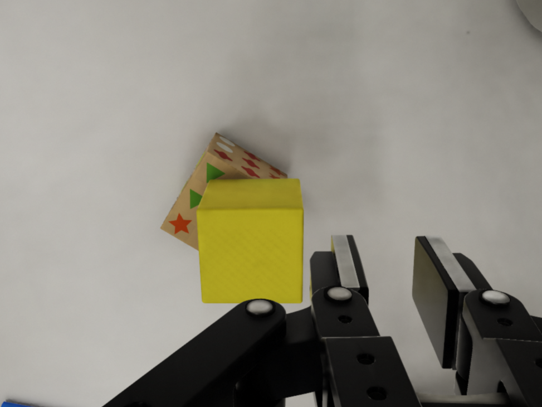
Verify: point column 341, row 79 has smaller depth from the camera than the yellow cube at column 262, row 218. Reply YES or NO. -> NO.
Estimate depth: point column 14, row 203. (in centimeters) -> 35.7 centimeters.
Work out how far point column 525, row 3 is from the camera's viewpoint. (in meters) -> 0.295 meters.
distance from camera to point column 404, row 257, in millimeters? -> 365 millimeters.
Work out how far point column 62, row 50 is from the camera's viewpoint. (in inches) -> 12.8 inches.
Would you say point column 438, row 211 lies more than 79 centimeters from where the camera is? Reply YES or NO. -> NO.
